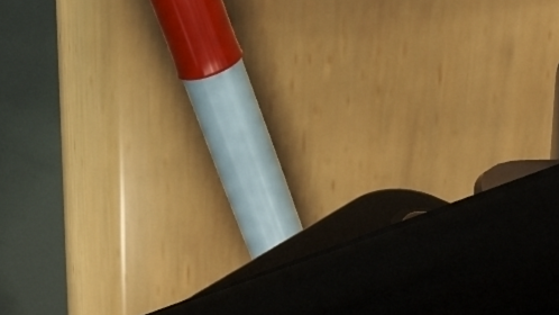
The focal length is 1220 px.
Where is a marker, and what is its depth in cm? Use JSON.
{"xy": [243, 172], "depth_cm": 22.0}
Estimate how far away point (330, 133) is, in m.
0.231
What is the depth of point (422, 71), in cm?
22.6
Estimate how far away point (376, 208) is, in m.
0.118
